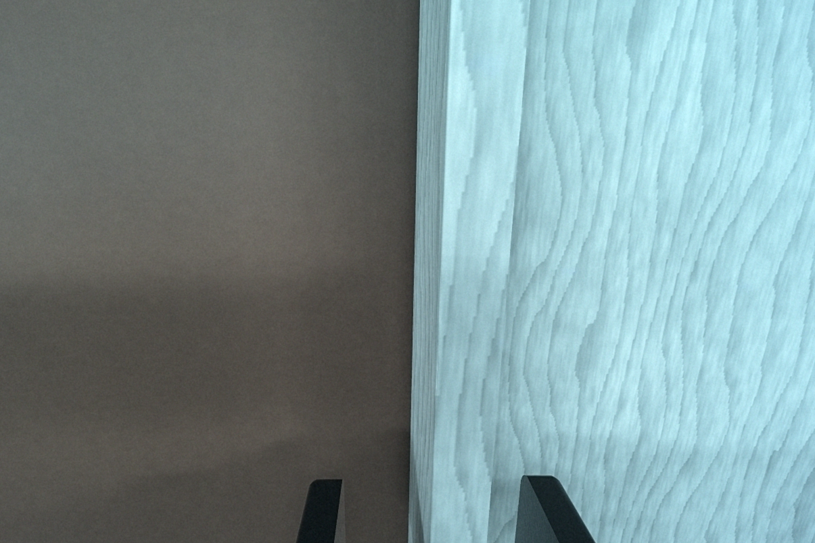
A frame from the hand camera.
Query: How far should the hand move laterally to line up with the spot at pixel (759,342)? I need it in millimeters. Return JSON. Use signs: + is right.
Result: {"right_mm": 72}
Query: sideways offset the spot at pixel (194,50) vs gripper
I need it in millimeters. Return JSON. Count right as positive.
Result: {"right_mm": -46}
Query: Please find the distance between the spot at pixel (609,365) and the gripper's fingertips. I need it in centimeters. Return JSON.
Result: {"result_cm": 5.0}
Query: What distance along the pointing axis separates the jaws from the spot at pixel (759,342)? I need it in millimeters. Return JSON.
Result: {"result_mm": 17}
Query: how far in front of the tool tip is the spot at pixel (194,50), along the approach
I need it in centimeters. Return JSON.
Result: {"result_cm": 2.2}
